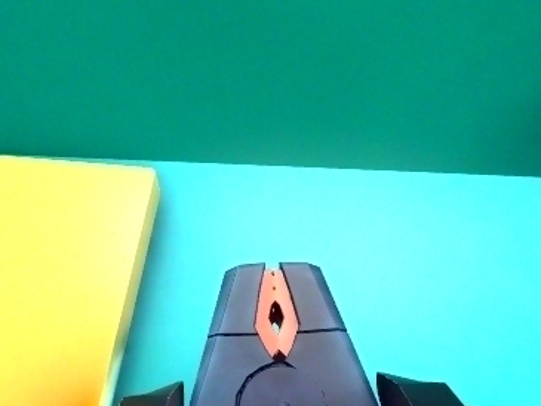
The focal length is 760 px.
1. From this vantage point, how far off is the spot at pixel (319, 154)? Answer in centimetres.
39.4
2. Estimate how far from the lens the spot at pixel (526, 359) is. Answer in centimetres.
33.5
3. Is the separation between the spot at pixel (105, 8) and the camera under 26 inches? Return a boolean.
True
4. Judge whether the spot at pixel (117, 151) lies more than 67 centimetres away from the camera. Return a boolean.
False
